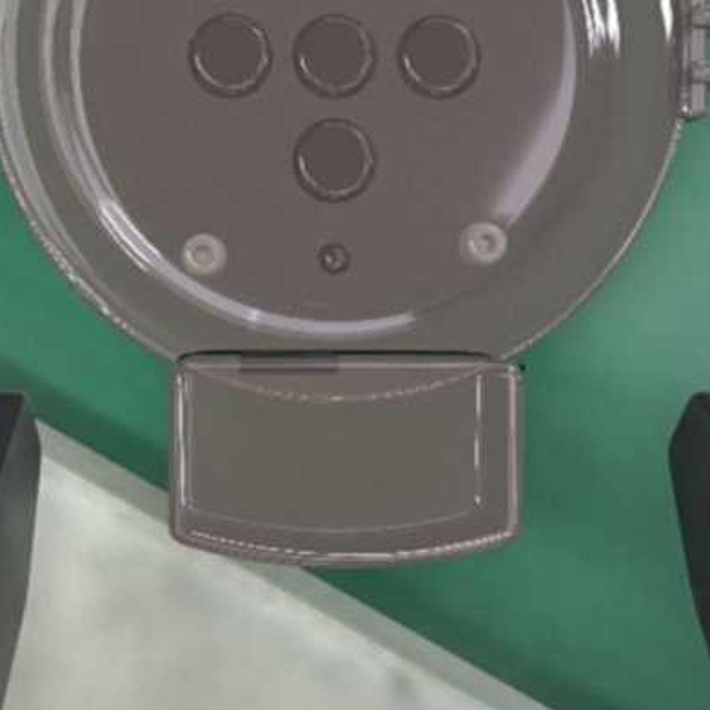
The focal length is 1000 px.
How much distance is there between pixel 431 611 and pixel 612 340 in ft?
0.15

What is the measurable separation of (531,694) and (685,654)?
0.073 feet

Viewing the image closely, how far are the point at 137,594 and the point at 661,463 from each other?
0.07 m

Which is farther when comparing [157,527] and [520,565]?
[520,565]

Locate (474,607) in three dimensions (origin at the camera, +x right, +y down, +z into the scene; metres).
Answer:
(0.016, 0.035, 0.142)

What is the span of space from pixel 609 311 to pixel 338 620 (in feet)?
0.19

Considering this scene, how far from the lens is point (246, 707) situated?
0.12 metres

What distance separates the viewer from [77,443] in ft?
0.44

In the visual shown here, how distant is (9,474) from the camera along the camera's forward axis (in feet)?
0.30

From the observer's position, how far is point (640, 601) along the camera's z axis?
0.474 feet

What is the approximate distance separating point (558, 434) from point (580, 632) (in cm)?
2.8

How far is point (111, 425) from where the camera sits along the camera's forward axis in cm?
13.5

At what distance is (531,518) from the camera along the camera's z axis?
0.466ft

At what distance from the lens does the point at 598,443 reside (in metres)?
0.14

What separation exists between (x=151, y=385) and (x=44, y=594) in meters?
0.03

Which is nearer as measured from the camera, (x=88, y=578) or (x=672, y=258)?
(x=88, y=578)

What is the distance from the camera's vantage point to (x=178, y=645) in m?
0.12

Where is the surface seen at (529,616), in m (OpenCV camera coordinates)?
(0.024, 0.036, 0.143)

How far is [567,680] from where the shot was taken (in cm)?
14.4

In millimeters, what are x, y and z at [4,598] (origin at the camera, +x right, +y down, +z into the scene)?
(-32, 22, 90)
